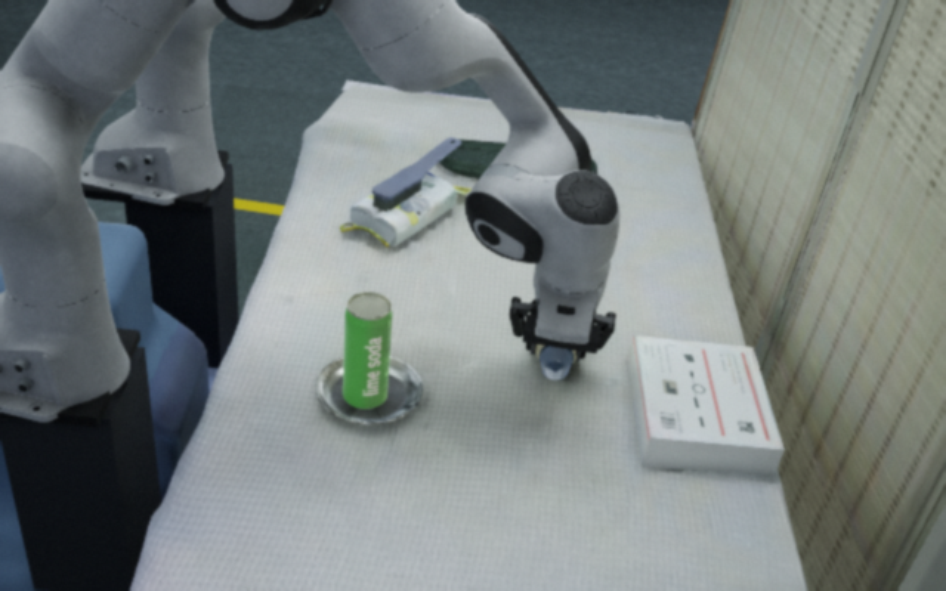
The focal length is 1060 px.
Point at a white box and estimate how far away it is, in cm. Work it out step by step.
Location: (686, 380)
Edge pixels: (632, 400), (771, 409)
Size in pixels = √((771 − 632)² + (409 − 400)²) = 139 px
Physical size ≈ 17.2 cm
Distance = focal length × physical size ÷ size in pixels = 1060 × 17.2 ÷ 139 = 131.2 cm
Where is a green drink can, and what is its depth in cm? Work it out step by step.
Location: (368, 362)
Edge pixels: (365, 409), (369, 292)
Size in pixels = √((369 − 365)² + (409 − 292)²) = 117 px
Physical size ≈ 14.9 cm
Distance = focal length × physical size ÷ size in pixels = 1060 × 14.9 ÷ 117 = 135.0 cm
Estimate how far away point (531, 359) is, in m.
1.446
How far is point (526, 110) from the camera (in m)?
1.219
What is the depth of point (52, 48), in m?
1.037
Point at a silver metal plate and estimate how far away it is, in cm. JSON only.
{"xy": [408, 396], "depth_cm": 135.7}
